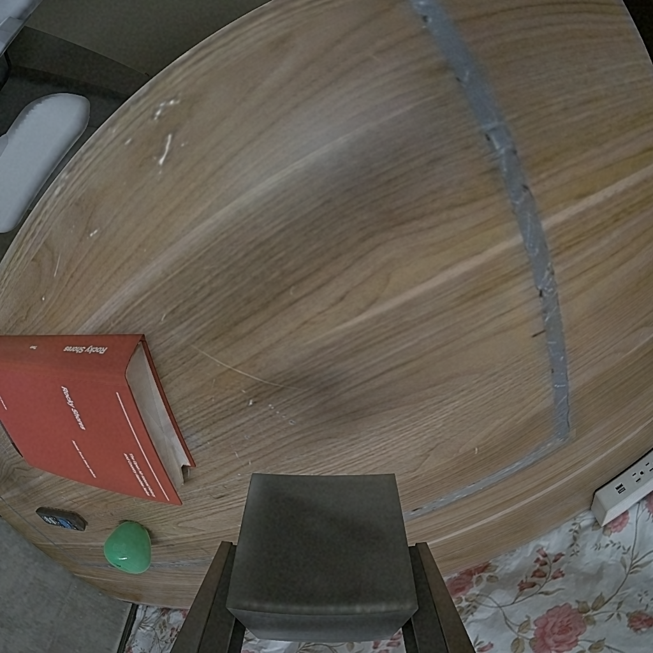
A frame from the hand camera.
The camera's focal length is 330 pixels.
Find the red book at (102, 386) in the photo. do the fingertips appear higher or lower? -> The fingertips are lower in the photo.
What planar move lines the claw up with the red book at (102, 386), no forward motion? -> It needs 0.165 metres to the left and 0.030 metres up.
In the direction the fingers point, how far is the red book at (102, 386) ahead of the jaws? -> 0.098 metres more.
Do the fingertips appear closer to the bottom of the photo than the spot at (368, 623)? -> No.
